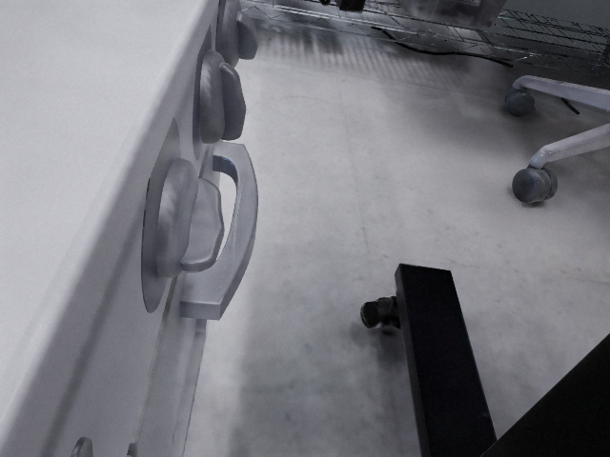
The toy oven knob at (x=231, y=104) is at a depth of 19cm.
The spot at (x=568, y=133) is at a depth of 117cm.
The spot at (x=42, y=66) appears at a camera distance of 9cm.
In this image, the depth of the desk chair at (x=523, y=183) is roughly 88cm.
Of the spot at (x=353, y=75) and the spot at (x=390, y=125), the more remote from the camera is the spot at (x=353, y=75).
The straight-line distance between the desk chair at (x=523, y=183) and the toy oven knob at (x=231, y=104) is 81cm.
